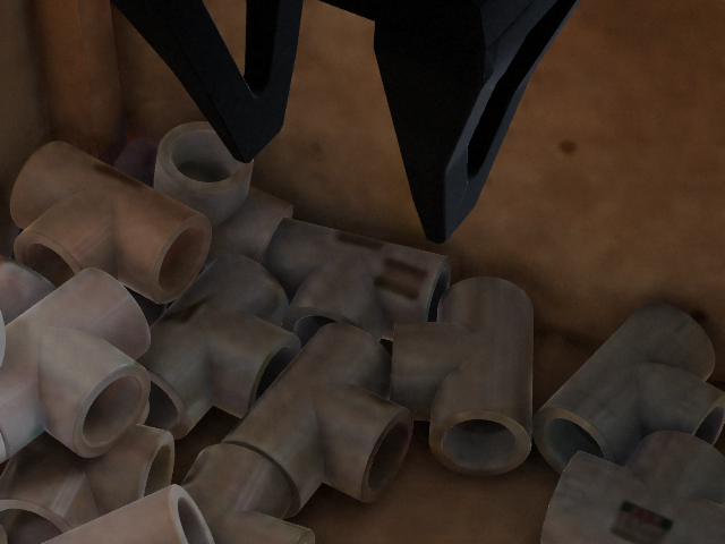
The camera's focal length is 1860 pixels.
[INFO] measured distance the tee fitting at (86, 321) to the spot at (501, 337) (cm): 13.8
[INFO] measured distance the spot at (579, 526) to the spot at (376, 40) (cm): 30.0
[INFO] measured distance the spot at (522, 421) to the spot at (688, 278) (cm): 7.7
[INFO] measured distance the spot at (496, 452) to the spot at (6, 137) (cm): 19.6
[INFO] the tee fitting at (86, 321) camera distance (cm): 57.9
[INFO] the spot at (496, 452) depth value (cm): 61.8
